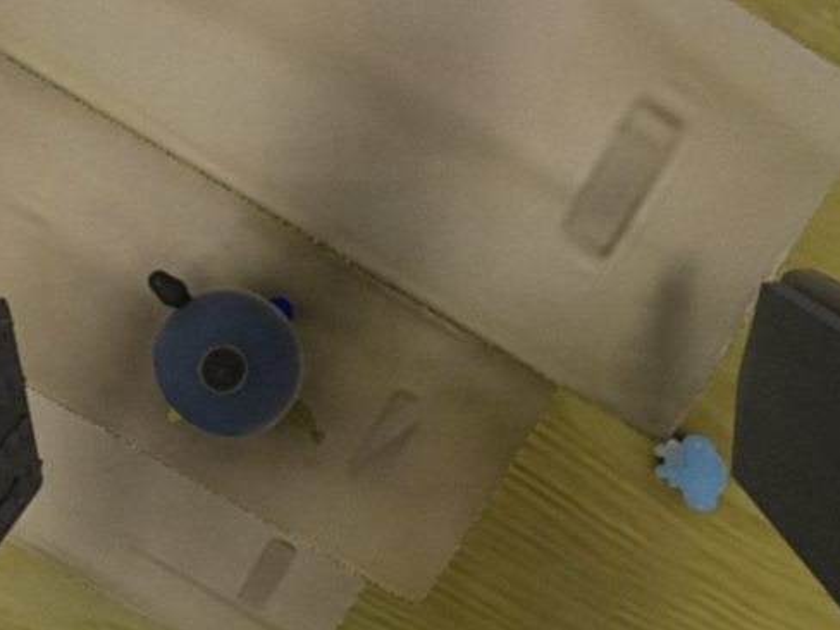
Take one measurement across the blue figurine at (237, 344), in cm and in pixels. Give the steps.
Real size ≈ 2.7 cm
Opposite edges: (231, 437), (242, 289)
Apparent size = √((242 − 231)² + (437 − 289)²) = 148 px
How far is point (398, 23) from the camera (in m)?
0.11
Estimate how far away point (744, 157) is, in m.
0.11
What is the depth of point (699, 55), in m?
0.11
